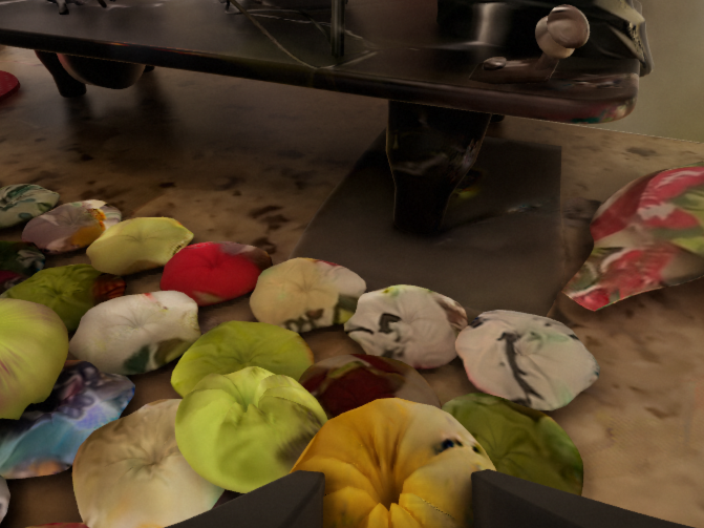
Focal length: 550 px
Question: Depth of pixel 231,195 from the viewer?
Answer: 241 millimetres.

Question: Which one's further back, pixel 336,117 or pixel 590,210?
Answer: Pixel 336,117.

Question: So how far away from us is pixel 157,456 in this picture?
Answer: 124 millimetres.

